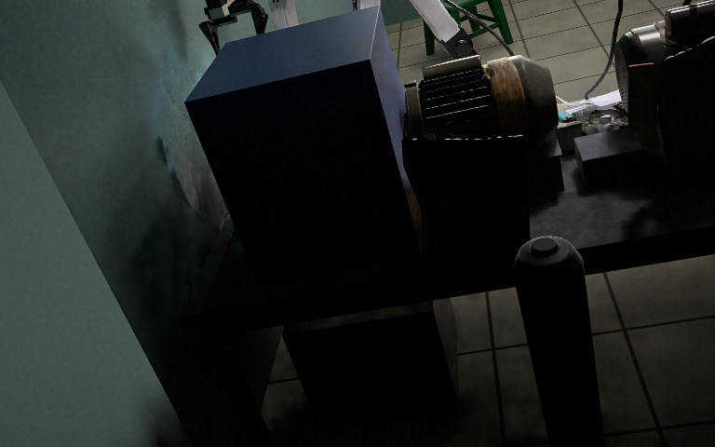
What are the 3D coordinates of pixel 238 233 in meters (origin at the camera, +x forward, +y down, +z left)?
(1.348, 0.017, 0.212)

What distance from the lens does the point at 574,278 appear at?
1141 millimetres

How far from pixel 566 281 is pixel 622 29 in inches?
89.33

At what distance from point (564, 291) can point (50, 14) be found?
2.929 feet

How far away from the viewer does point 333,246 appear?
1348 mm

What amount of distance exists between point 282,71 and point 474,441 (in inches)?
31.17

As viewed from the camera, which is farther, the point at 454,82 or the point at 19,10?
the point at 454,82

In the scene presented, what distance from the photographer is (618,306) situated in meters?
1.680

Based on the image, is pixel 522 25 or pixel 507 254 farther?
pixel 522 25

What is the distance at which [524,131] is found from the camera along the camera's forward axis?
1.346m

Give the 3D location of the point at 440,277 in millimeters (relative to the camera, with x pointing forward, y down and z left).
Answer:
(1290, 92, -142)

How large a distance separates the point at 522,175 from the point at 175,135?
708 mm

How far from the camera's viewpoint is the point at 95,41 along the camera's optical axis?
1275 mm

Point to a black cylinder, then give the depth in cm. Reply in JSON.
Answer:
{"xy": [559, 292], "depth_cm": 114.2}

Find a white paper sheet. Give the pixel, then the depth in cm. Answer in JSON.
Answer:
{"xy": [603, 98], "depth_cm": 165.7}

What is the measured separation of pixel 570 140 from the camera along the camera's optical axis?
1502mm

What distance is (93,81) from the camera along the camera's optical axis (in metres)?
1.247

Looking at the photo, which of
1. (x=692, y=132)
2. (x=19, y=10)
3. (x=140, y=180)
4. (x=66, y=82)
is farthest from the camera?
(x=140, y=180)

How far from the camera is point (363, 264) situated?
1363 millimetres
